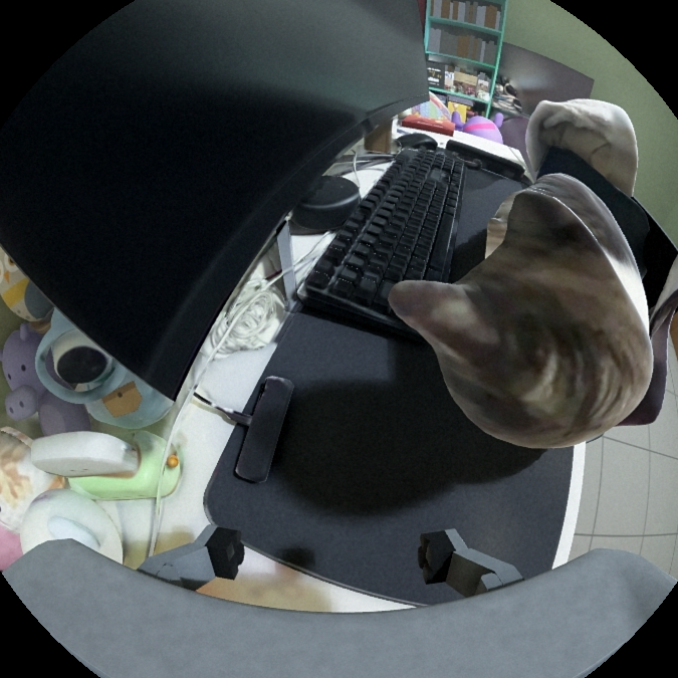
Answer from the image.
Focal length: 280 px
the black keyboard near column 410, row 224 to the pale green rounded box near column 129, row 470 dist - 37.2 cm.
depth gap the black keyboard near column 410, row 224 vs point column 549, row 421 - 23.2 cm.
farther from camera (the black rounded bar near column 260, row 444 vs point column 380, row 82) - Point column 380, row 82.
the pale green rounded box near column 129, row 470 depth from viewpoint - 15.0 cm.
